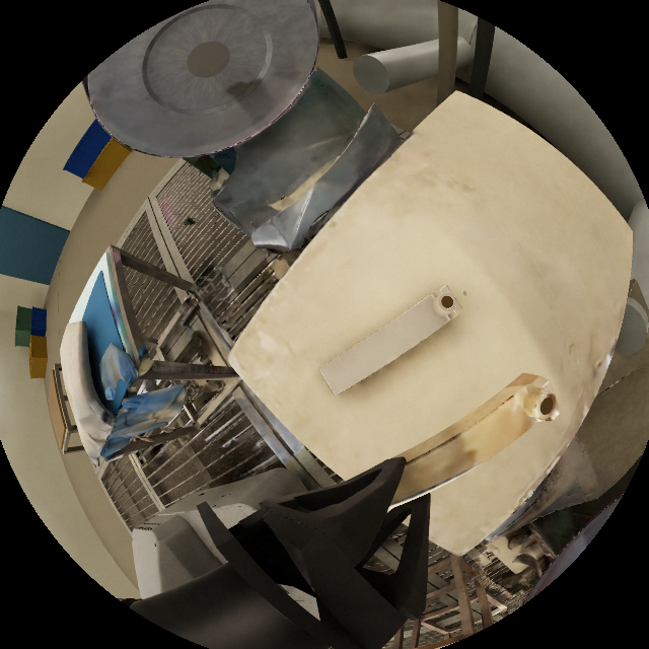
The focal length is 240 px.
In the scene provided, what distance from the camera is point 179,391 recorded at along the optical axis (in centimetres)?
42.1

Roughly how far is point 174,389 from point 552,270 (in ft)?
2.027

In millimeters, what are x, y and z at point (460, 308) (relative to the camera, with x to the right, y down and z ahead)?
(102, -12, 158)

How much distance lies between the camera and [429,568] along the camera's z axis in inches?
16.48

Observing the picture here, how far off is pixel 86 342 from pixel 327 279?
1.533 feet

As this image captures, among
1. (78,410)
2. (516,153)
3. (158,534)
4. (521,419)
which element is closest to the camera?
(521,419)

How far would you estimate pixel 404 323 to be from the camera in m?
0.180

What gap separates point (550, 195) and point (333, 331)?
313 millimetres

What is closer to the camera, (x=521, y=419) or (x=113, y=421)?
(x=521, y=419)

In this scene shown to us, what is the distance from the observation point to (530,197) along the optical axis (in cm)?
16.9

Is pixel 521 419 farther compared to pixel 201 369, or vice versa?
pixel 201 369

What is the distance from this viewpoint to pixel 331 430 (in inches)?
8.07

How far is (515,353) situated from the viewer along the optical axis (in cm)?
16.7

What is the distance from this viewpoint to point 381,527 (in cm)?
9.6

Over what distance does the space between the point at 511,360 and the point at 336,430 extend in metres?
0.176

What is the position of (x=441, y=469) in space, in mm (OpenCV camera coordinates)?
(66, 81, 105)

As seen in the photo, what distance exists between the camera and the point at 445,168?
0.199m
